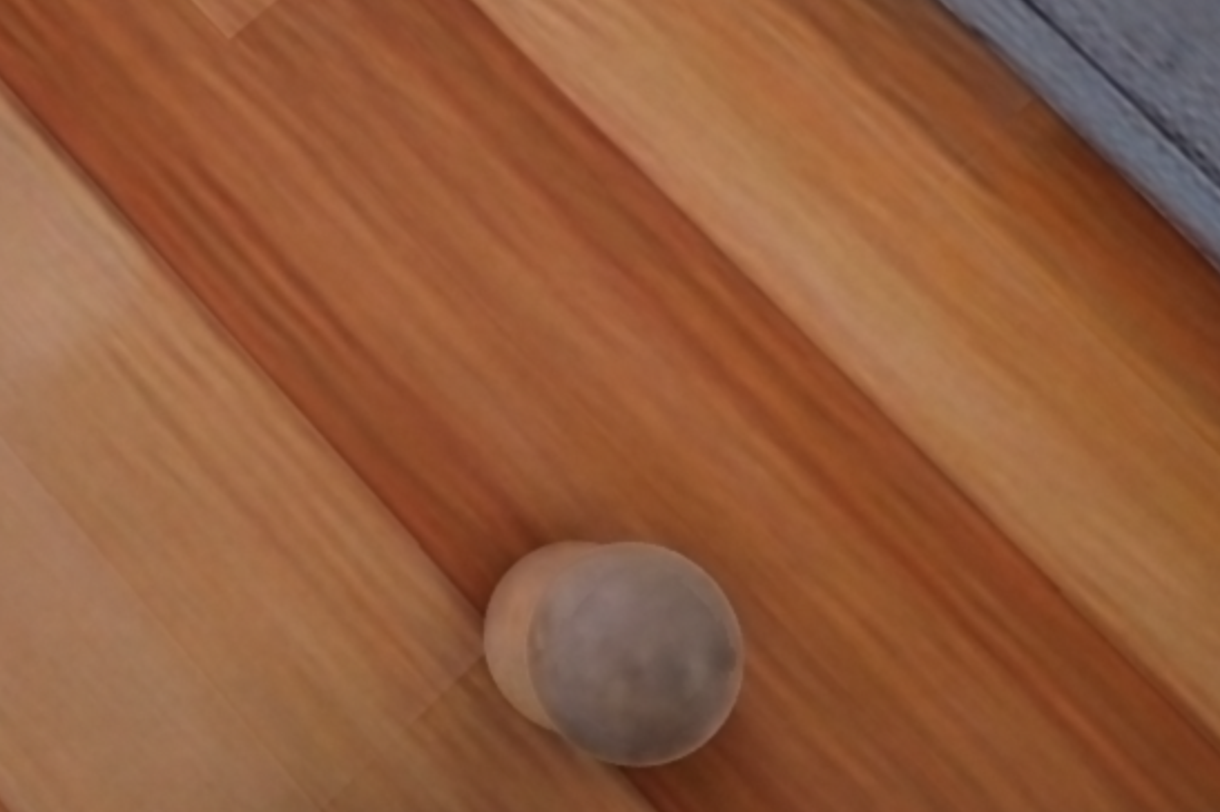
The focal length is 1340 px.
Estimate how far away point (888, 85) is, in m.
0.192
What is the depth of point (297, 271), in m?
0.187
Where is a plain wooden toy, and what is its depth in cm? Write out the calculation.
Pixel: (554, 623)
Endpoints: (609, 762), (617, 542)
Size in pixels = √((617 - 609)² + (762 - 542)²) = 220 px
True size ≈ 2.0 cm
Depth = focal length × true size / size in pixels = 1340 × 2.0 / 220 = 12.2 cm
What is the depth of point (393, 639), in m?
0.176
